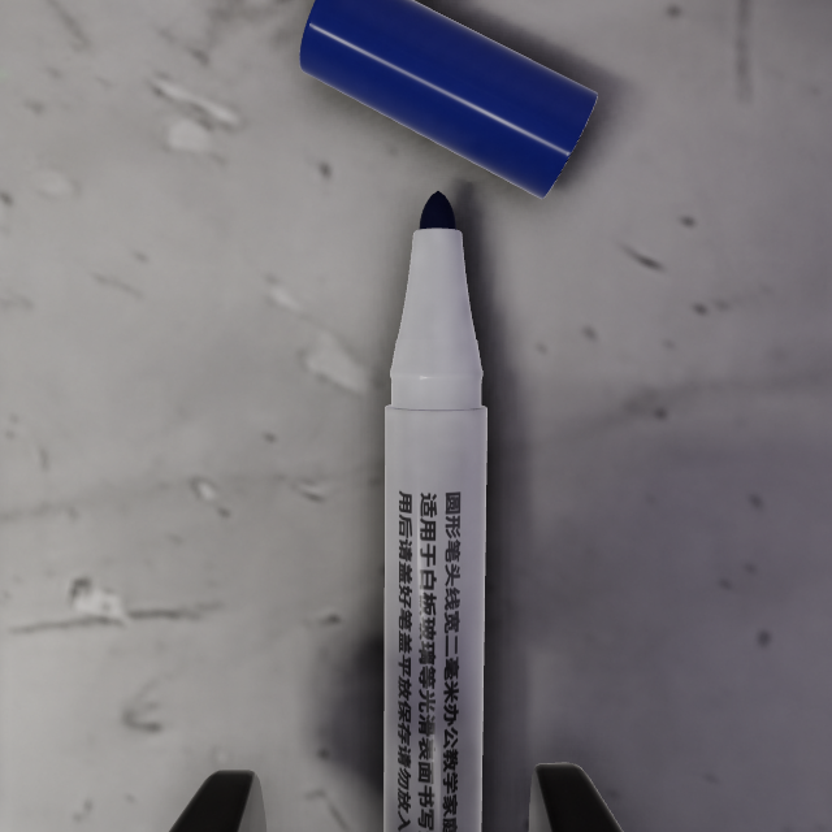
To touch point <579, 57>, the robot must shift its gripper 0.025 metres to the right, 0.080 metres up and 0.051 metres forward.
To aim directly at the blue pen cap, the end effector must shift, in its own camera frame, up.
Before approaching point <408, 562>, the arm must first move 0.002 metres to the right and 0.025 metres up.
